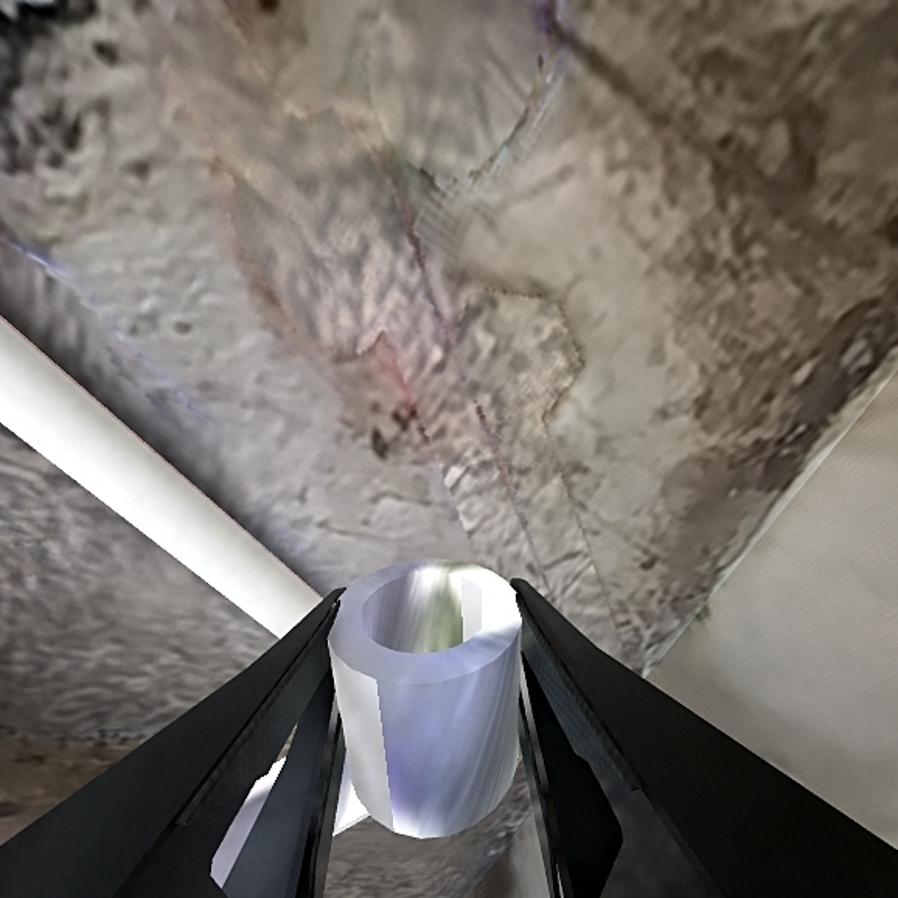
Along where the gripper points, the separation between its tips and the white pvc pipe located at <103, 452> is 7.9cm.
The side offset from the fingertips to the white pvc pipe located at <103, 452> works out to 13.7cm to the left.
The gripper's vertical error to the white pvc pipe located at <103, 452>, expressed in its own frame, is 1.4cm up.
